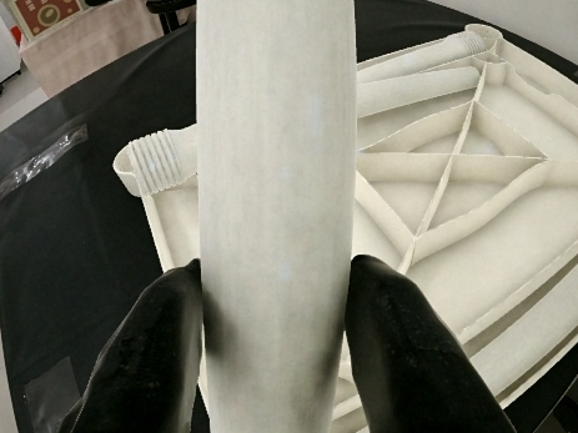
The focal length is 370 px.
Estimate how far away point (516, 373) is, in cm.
18.2
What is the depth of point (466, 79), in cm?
36.9
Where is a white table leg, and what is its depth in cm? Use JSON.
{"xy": [256, 221], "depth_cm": 7.2}
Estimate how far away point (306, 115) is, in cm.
6.5
